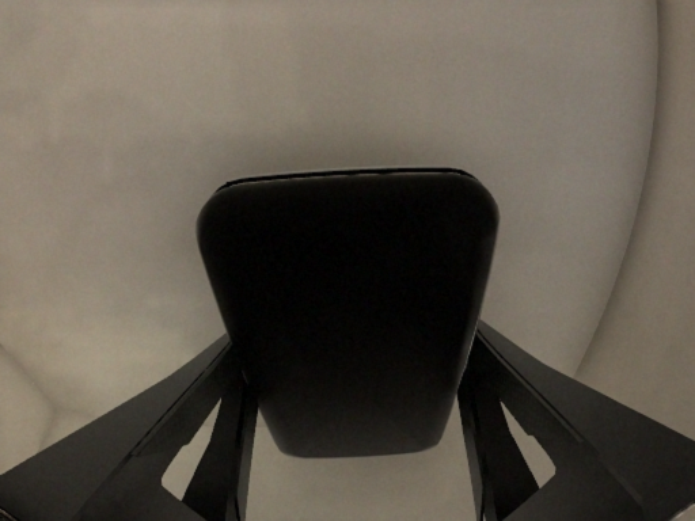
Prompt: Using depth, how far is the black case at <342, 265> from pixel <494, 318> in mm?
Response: 73 millimeters or so.

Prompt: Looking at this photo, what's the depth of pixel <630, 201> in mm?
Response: About 87 millimeters from the camera.

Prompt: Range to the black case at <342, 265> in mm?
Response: 65 millimeters from the camera.

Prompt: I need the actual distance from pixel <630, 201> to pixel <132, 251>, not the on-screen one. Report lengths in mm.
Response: roughly 166 millimeters

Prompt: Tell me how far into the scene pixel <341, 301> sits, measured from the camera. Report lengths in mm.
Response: 70 millimeters.

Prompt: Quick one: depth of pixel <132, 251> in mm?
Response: About 92 millimeters from the camera.

